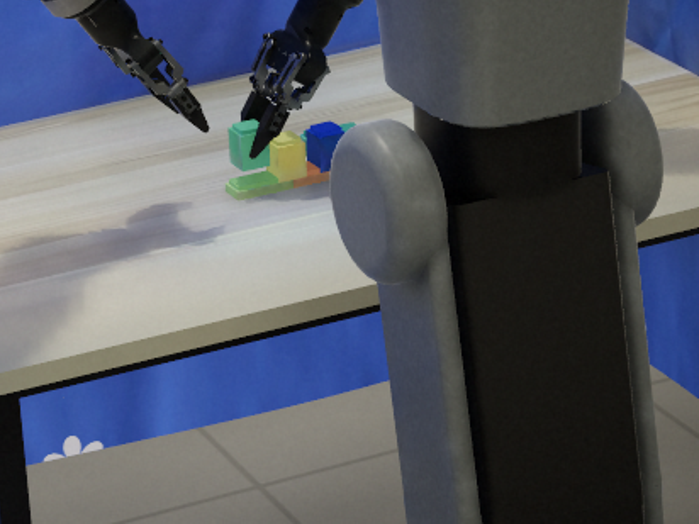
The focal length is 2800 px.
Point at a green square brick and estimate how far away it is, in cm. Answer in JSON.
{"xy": [243, 144], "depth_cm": 285.7}
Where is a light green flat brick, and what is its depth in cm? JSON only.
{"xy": [258, 180], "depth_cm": 289.1}
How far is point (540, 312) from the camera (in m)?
2.433
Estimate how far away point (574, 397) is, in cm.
246.1
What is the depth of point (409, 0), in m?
2.341
